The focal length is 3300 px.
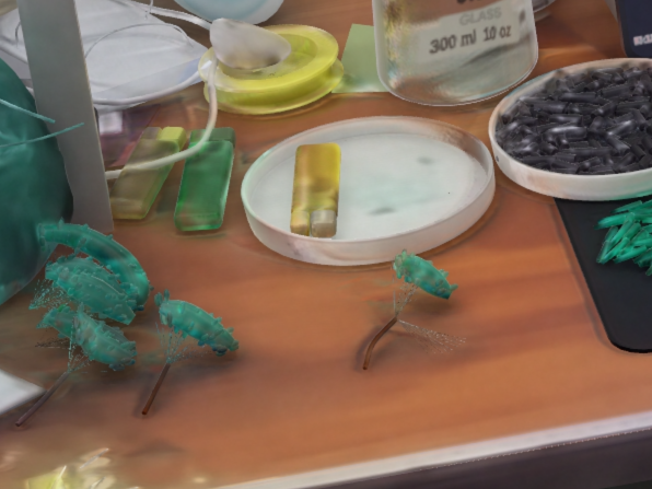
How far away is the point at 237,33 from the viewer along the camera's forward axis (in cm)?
165.3

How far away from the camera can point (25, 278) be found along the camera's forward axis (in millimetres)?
1499

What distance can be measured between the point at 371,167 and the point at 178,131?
0.104 metres

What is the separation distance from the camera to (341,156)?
1.572 metres

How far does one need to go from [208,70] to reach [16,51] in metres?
0.111

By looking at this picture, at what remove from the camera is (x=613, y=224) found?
1489 mm

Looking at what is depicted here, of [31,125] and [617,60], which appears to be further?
[617,60]

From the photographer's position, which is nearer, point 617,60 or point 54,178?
point 54,178

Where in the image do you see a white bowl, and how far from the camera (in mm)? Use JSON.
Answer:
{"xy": [640, 185], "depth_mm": 1505}

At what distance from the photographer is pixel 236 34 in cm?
165.2

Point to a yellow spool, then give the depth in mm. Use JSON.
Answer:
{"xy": [287, 79], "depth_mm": 1624}

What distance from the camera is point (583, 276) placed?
4.785 ft

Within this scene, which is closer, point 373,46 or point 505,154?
point 505,154

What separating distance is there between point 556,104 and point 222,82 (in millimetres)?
171

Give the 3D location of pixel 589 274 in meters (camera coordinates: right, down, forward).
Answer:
(0.116, 0.013, 1.457)

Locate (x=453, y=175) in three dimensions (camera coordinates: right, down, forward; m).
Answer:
(0.060, -0.032, 1.546)

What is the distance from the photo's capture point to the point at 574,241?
1.483 meters

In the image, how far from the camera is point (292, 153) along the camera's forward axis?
157.7cm

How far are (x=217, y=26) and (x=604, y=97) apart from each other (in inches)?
8.21

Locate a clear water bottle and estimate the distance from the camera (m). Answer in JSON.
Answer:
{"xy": [454, 11], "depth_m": 1.581}
